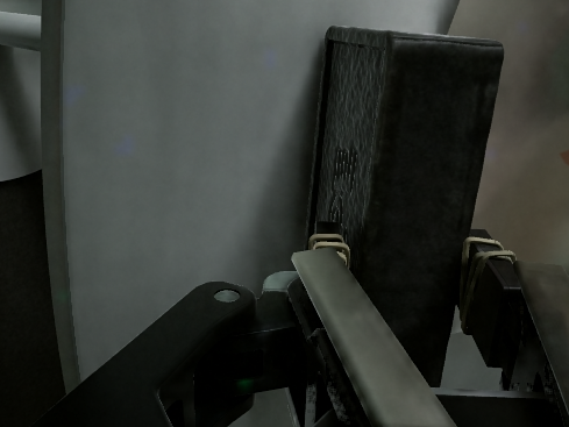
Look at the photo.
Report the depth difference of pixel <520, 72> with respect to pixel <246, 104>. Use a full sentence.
Behind pixel <246, 104>, at a greater camera distance, sits pixel <520, 72>, by 6.3 centimetres.
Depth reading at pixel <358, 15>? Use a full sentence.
Pixel <358, 15> sits 19.1 centimetres from the camera.
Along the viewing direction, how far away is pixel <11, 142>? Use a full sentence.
The distance between the lens and pixel <11, 142> is 120.7 centimetres.
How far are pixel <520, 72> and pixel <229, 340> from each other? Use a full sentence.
Measured point to point, pixel <520, 72> and pixel <229, 340> are 16.8 centimetres apart.
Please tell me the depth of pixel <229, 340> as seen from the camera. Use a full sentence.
Seen from the camera, pixel <229, 340> lies at a depth of 11.6 centimetres.
